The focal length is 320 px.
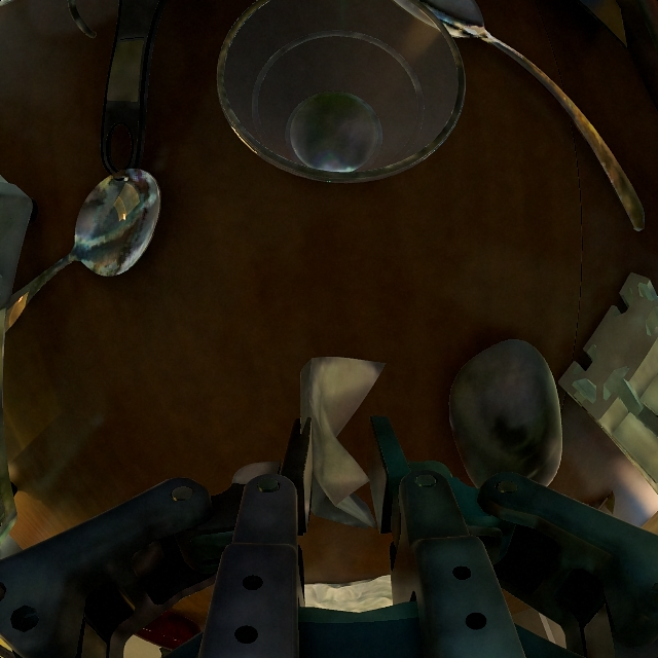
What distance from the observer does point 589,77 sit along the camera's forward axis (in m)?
0.087

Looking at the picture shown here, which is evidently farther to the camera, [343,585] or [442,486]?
[343,585]

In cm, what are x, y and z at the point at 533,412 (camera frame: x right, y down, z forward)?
(8.7, 3.6, 11.5)

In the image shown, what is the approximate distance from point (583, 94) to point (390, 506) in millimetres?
198

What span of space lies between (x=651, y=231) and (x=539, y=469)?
15.5 centimetres

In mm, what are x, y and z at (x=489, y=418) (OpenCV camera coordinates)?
(68, 38, 119)

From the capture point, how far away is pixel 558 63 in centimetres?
8.7

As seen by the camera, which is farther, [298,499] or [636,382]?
[636,382]

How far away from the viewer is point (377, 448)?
0.086 m

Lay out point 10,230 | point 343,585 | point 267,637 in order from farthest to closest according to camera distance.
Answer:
point 343,585 → point 10,230 → point 267,637

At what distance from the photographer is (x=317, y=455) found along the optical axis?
10.4 centimetres

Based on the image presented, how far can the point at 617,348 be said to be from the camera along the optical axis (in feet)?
0.377

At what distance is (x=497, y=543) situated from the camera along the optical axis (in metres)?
0.053

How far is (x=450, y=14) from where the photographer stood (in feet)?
0.273

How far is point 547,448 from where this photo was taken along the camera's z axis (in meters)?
0.119

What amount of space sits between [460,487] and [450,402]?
76mm

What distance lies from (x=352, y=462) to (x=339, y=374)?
2.9cm
